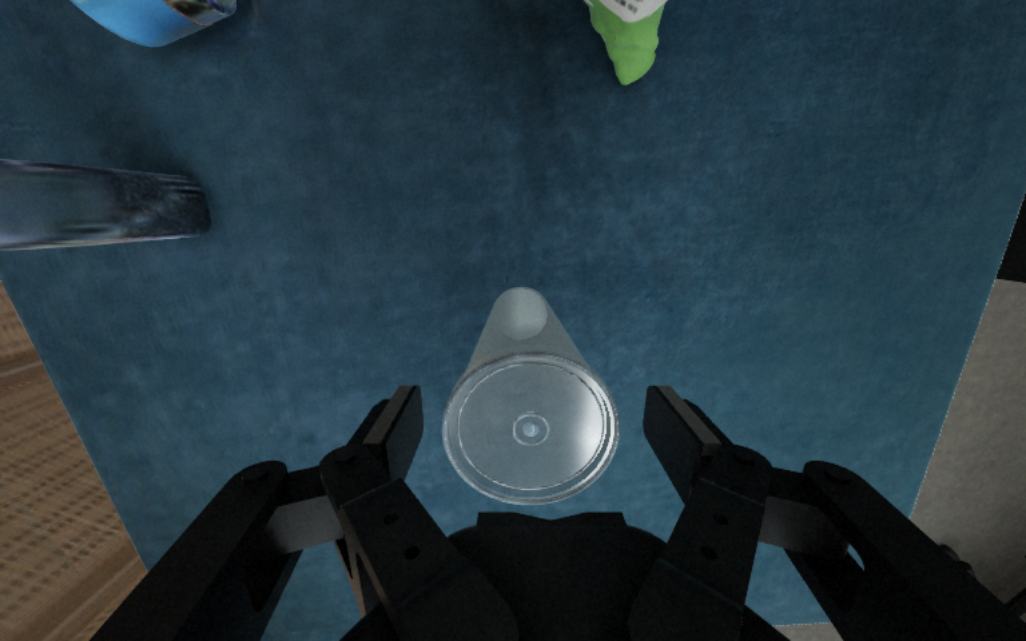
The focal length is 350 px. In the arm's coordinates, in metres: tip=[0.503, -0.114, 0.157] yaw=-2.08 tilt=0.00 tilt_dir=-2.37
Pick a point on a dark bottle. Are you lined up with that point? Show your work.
Dark bottle: at (127, 196)
Where the gripper would land: (523, 314)
Error right in the picture: about -0.207 m
Error up in the picture: about 0.077 m
Picture right, in the arm's axes = (cos(yaw), sin(yaw)) = (cos(-2.08), sin(-2.08)) = (-0.487, -0.873)
Picture up, in the arm's axes = (-sin(yaw), cos(yaw)) = (0.873, -0.487)
Move = error right * picture right + error up * picture up = -0.207 * (-0.487, -0.873) + 0.077 * (0.873, -0.487) = (0.168, 0.143) m
New position = tip + move = (0.503, -0.114) + (0.168, 0.143) = (0.671, 0.029) m
Distance to move = sqrt(0.168^2 + 0.143^2) = 0.221 m
Lined up (within 0.02 m)? 0.221 >= 0.02, so no
